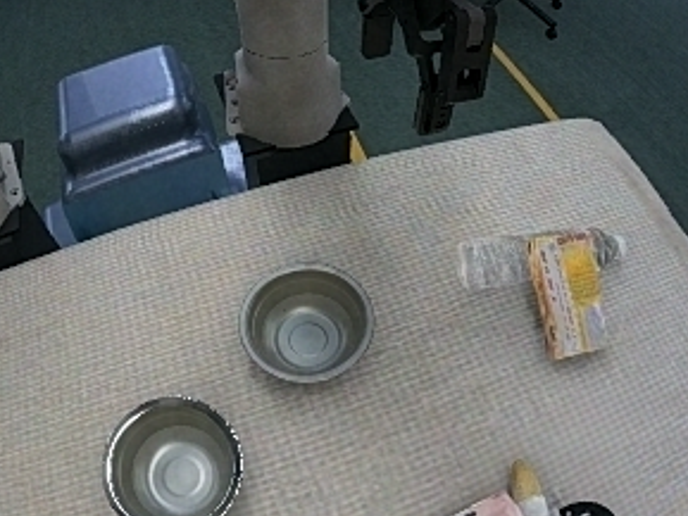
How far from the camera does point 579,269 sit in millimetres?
555

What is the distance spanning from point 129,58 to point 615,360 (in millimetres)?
856

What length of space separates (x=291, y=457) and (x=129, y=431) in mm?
160

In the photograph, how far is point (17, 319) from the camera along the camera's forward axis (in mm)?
571

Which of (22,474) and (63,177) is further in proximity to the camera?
(63,177)

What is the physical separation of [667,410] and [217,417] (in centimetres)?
49.5

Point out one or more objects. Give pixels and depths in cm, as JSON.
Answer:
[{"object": "steel bowl", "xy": [165, 448], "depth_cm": 49.1}, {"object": "clear plastic bottle", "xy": [482, 255], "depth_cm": 56.7}, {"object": "yellow box", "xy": [570, 279], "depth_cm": 55.2}]

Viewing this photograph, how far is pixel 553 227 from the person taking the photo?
0.668m

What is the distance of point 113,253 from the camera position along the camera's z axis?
628mm

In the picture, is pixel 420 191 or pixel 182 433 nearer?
pixel 182 433

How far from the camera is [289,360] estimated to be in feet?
1.810

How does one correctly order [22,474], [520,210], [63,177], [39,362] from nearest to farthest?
[22,474] < [39,362] < [520,210] < [63,177]

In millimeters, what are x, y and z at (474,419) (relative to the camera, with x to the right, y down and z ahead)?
(135, 163, 520)

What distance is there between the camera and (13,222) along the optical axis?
65.0 centimetres

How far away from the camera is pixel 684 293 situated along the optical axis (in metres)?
0.616

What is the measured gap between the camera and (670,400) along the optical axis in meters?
0.531

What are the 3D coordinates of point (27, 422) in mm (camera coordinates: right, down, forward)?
(-349, 173, 499)

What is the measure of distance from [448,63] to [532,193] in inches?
18.72
